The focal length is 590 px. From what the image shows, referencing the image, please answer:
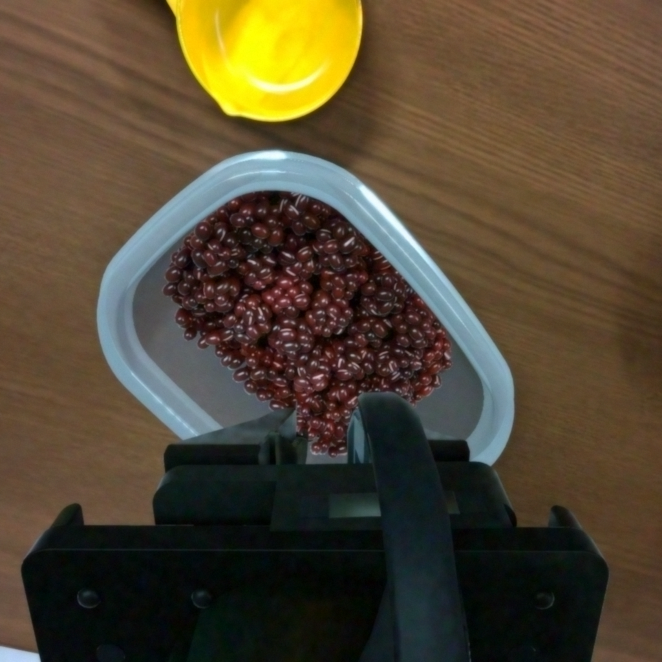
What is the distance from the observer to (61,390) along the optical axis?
31.5 centimetres

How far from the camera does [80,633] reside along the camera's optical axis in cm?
10.5

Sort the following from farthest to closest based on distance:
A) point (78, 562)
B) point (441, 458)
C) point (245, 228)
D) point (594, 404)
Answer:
point (594, 404) > point (245, 228) > point (441, 458) > point (78, 562)

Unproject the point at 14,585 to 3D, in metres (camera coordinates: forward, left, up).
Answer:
(0.392, 0.212, -0.170)

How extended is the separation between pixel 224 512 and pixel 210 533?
17 millimetres

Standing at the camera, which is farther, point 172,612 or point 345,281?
point 345,281

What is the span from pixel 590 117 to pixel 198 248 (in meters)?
0.17

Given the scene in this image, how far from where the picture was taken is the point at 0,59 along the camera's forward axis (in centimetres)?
23.6

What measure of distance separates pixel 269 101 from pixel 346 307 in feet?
0.29

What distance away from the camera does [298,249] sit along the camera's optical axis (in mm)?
241

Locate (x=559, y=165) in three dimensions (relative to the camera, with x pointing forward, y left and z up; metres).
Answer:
(0.257, -0.100, 0.073)

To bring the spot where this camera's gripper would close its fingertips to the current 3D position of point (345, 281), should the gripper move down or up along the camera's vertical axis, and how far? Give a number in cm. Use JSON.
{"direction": "up", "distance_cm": 5.3}

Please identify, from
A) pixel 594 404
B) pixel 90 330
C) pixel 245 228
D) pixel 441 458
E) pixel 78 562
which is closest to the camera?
pixel 78 562

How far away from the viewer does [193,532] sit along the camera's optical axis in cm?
10.3

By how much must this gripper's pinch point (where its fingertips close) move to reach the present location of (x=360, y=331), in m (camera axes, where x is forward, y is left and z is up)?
(0.055, -0.014, 0.032)

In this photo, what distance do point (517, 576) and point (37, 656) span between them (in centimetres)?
45.4

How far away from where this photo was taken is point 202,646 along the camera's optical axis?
9.4cm

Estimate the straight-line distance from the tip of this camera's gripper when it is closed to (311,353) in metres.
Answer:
0.07

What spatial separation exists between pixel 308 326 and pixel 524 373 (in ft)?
0.41

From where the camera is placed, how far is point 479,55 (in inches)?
9.27

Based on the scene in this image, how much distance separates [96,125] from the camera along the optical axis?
249 mm

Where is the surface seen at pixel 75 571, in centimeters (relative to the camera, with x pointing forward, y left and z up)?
(10.1, 4.4, -4.1)

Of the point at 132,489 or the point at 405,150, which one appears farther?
the point at 132,489

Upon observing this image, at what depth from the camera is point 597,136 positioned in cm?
25.1

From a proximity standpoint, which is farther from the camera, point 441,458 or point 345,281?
point 345,281

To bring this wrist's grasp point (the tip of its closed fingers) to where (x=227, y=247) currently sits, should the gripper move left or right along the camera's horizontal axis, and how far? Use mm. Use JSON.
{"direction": "left", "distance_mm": 39}

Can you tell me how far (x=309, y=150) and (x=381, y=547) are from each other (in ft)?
0.63
